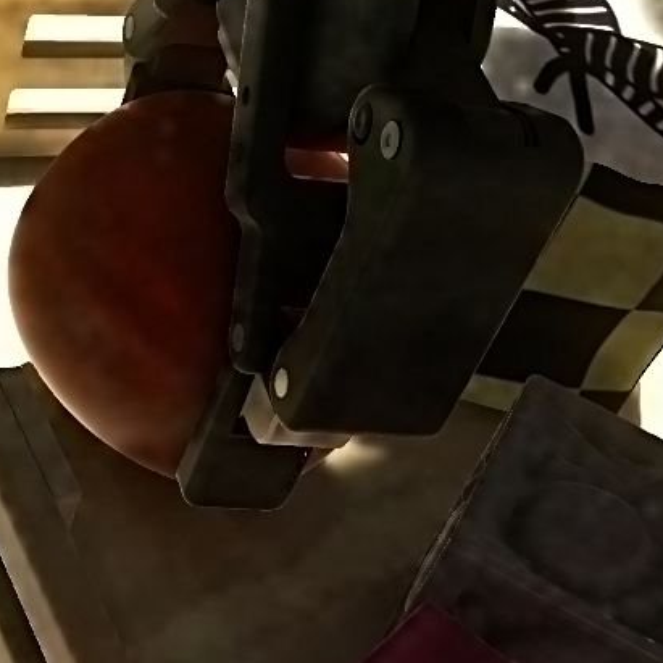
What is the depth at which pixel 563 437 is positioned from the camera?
321 millimetres

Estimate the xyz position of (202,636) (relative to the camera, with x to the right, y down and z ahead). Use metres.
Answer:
(-0.025, 0.059, 0.325)

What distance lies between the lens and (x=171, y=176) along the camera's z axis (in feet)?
1.021

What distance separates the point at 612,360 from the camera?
1.320 feet

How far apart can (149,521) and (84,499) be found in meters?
0.014

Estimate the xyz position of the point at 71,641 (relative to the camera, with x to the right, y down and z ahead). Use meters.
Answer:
(-0.039, 0.046, 0.250)

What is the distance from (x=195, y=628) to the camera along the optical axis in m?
0.326

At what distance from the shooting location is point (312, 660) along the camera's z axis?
0.330 m

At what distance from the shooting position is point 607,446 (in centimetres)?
32.6

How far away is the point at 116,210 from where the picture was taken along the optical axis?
1.017 ft

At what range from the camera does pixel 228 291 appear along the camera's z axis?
12.01 inches

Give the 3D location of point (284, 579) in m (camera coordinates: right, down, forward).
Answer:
(-0.009, 0.050, 0.344)

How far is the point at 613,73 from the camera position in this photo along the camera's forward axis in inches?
14.96

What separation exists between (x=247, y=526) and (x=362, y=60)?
12.2cm

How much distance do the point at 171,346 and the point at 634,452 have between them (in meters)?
0.090
